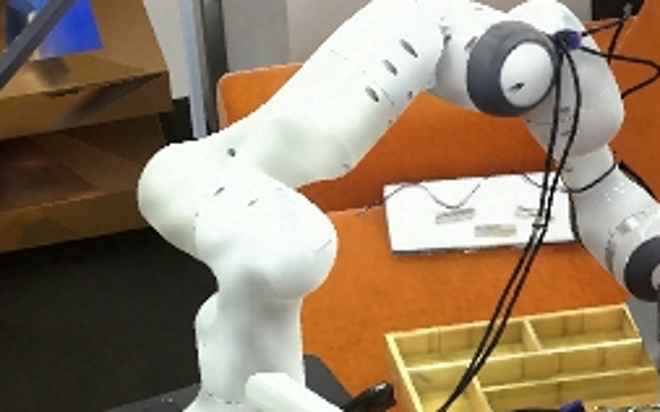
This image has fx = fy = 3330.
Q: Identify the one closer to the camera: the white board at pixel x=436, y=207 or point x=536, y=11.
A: Point x=536, y=11
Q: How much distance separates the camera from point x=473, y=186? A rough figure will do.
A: ~4.8 m
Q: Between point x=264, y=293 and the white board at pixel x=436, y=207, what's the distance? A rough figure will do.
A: ~1.4 m
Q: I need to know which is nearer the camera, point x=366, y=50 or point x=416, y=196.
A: Point x=366, y=50
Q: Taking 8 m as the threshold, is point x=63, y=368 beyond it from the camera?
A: No
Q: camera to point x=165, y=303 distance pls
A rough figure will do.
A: ~5.4 m
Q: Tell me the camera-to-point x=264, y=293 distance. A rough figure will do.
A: ~3.4 m
